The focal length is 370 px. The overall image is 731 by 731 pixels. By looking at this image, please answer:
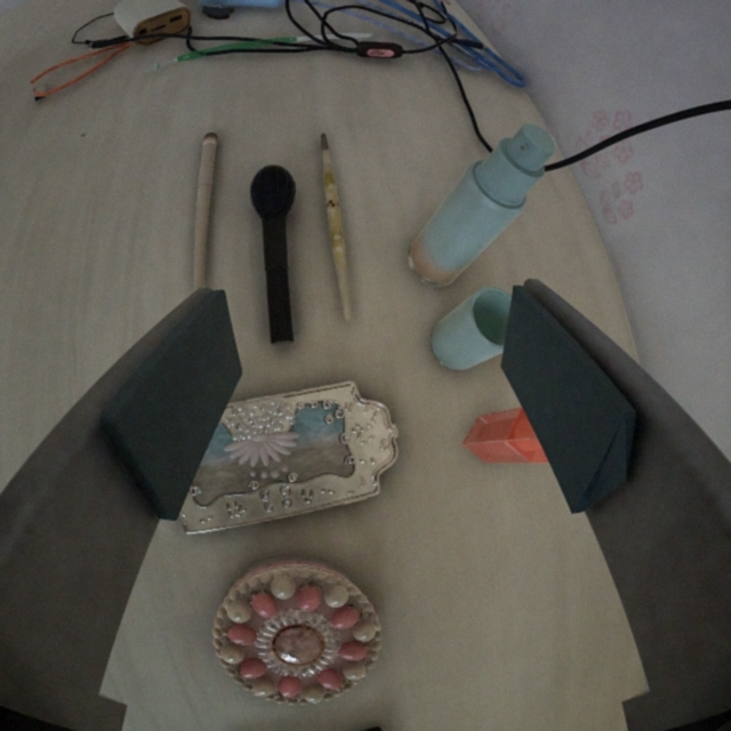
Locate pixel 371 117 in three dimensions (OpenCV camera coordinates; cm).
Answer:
(0.5, -19.8, 24.4)

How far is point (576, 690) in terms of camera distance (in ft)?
0.578

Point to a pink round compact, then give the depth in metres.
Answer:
(263, 615), 0.131 metres

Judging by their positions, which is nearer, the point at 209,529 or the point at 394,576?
the point at 209,529

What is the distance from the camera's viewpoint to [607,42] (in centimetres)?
19.2

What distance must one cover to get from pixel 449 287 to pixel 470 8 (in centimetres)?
53.0

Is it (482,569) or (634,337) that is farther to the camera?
(634,337)

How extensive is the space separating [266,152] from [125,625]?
0.996ft

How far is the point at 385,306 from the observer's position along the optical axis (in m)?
0.207

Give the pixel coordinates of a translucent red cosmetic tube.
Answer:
[492, 438]

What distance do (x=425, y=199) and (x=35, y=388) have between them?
276mm

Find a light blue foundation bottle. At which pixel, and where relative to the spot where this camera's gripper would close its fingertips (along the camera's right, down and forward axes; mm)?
(522, 154), offset (61, -75, 41)

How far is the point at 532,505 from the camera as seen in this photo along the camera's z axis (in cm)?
20.2

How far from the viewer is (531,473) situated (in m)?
0.206

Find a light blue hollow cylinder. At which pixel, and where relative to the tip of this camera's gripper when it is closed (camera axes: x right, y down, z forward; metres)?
(470, 340), offset (0.049, -0.004, 0.092)

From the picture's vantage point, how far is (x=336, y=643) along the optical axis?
0.137 meters

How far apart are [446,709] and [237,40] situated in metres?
0.561

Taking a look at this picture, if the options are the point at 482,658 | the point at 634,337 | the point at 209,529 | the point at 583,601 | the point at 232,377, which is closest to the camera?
the point at 232,377

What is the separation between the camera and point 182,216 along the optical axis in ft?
0.624

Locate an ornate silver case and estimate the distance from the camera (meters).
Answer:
[287, 450], 0.161 meters

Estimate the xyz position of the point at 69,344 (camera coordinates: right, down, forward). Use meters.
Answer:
(-0.166, -0.012, 0.158)

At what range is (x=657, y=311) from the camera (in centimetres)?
23.3
